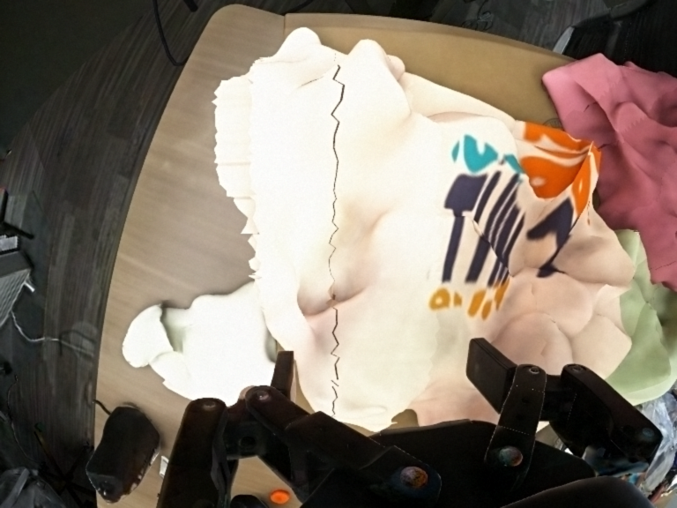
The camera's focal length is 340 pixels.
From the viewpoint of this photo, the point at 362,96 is 13.5 cm away.
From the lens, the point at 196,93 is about 43.6 cm away.
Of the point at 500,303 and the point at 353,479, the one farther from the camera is the point at 500,303.
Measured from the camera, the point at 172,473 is 6.6 cm away.
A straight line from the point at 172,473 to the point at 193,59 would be 53.5 cm long.
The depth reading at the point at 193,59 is 42.7 cm.
